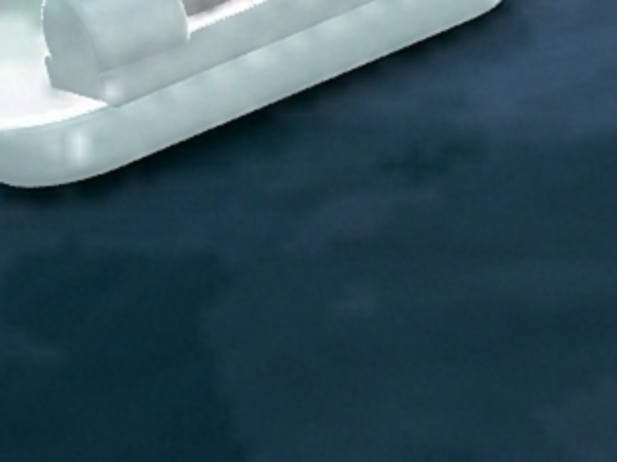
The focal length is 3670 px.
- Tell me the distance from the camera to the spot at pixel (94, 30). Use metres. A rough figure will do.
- It's about 0.38 metres away.
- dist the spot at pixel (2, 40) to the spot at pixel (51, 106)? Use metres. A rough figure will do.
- They're about 0.03 metres apart.
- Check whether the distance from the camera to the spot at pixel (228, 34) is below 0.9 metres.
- yes
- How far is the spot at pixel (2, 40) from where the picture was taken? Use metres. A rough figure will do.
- It's roughly 0.42 metres from the lens.
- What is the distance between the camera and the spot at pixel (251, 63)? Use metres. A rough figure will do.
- About 0.39 metres from the camera.
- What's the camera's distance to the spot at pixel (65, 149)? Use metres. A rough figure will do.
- The depth is 0.38 metres.
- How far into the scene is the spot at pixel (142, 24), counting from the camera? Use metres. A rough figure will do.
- Around 0.38 metres.
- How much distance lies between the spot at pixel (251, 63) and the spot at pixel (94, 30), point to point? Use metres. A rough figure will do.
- My estimate is 0.02 metres.
